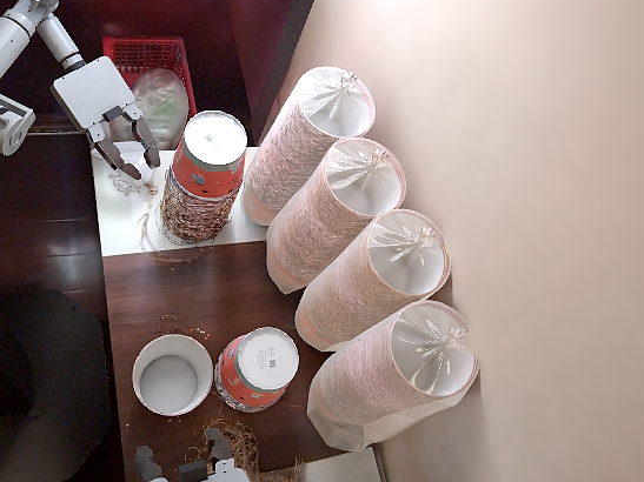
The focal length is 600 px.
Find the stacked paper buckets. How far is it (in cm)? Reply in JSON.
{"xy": [218, 159], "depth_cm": 123.9}
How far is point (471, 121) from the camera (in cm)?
101.7
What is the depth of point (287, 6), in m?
1.93
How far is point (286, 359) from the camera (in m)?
1.27
